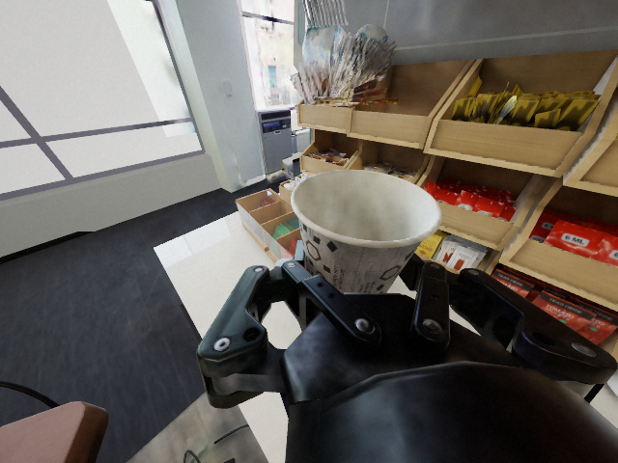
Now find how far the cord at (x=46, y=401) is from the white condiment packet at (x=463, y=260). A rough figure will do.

35 inches

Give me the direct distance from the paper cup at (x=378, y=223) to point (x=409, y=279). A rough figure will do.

2 inches

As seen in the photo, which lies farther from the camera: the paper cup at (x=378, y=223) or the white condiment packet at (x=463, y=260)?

the white condiment packet

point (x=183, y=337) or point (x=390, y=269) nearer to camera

point (x=390, y=269)

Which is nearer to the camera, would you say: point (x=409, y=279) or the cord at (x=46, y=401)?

point (x=409, y=279)

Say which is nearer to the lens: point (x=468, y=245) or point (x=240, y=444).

point (x=468, y=245)

